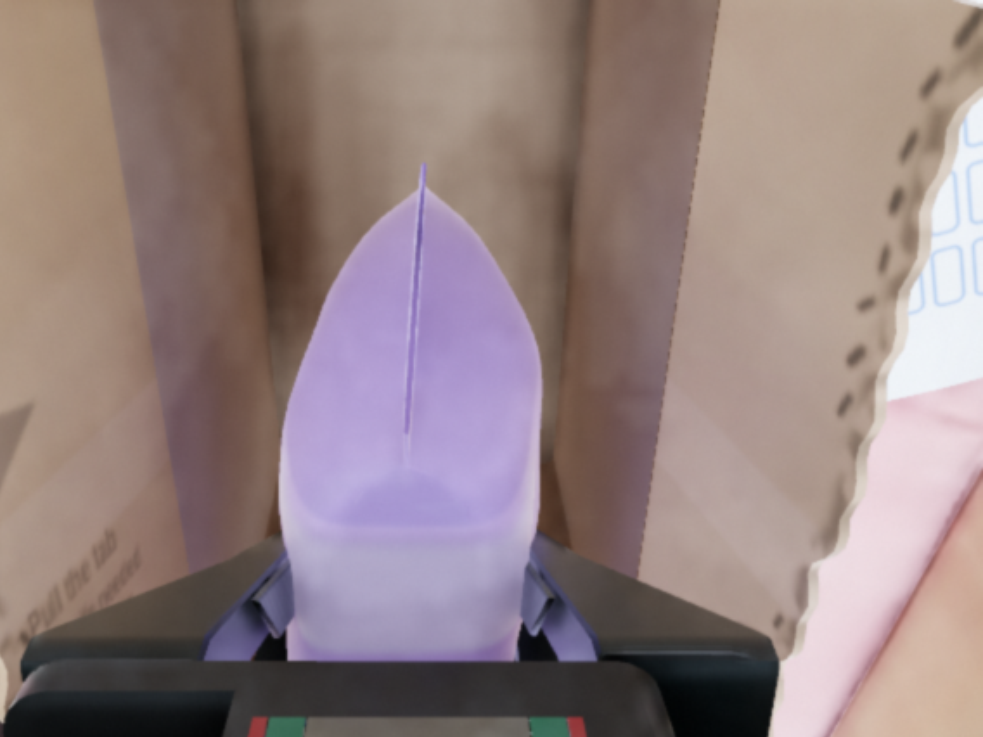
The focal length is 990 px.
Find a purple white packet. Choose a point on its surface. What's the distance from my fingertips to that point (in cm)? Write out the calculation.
Where the fingertips would meet: pixel (412, 563), depth ~ 19.0 cm
Purple white packet: pixel (433, 576), depth ~ 13.9 cm
Ahead = object depth - fingertip depth = 13.9 - 19.0 = -5.1 cm
Right of the fingertips ~ 0.4 cm
Down from the fingertips ~ -0.6 cm
Straight-line distance = sqrt(ahead**2 + right**2 + down**2) = sqrt((-5.1)**2 + 0.4**2 + (-0.6)**2) = 5.2 cm
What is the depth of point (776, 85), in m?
0.153
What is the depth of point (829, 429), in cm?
15.3
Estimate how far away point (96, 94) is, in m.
0.169
